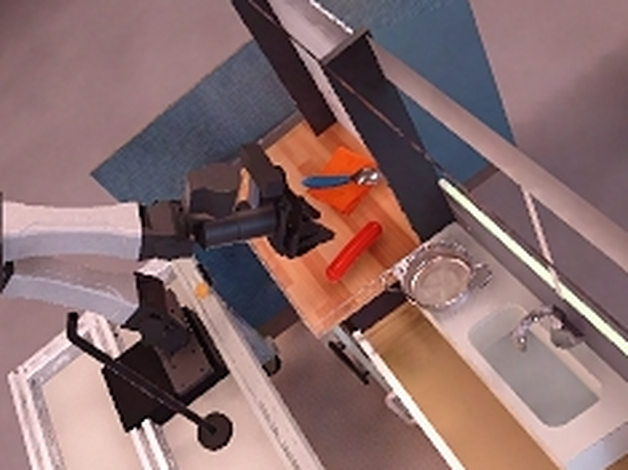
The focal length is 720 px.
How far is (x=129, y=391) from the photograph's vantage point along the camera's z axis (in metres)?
1.156

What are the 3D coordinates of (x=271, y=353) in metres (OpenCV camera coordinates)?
(-0.101, 0.267, 1.605)

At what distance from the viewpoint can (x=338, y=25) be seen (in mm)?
811

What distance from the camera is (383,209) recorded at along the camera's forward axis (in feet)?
3.769

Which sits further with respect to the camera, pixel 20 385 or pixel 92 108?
pixel 92 108

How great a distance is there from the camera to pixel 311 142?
4.237 ft

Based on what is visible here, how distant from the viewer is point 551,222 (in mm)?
1618

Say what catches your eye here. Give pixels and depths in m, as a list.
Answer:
- silver metal pan [431, 281]: 1.021 m

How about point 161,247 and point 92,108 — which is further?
point 92,108

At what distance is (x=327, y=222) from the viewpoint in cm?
117.9

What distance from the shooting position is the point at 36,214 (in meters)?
0.891

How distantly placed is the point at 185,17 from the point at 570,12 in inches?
53.00

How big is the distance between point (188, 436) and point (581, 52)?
4.308 feet

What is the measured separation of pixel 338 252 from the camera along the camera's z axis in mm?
1139

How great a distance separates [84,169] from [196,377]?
5.023 ft

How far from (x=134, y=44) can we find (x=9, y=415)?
1.480 m

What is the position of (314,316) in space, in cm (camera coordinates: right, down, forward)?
(-0.4, 12.4, 109.2)
